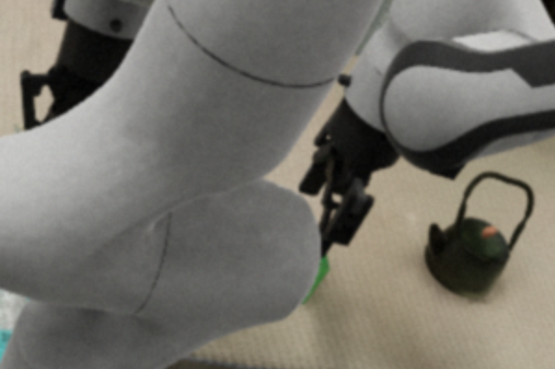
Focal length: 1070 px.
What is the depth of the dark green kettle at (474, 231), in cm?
128.9
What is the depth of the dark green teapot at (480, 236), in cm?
129.2
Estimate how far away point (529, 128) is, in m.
0.75
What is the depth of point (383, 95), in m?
0.82
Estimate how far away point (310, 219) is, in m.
0.72
